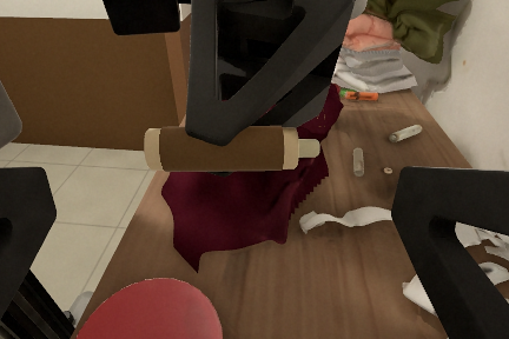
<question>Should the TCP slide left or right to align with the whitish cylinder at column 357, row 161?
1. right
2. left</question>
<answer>1. right</answer>
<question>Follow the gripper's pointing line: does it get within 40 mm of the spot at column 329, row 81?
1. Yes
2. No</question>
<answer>2. No</answer>
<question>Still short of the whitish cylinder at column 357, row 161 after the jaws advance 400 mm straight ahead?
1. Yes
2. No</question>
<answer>2. No</answer>
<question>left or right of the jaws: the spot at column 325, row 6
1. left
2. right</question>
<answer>2. right</answer>
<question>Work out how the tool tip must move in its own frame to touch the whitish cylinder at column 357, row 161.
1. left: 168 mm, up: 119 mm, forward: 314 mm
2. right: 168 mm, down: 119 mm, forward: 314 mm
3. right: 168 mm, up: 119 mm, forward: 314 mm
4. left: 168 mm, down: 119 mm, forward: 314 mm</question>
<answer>2. right: 168 mm, down: 119 mm, forward: 314 mm</answer>
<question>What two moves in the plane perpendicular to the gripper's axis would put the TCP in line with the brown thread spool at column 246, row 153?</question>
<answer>Right: 7 mm, up: 1 mm</answer>
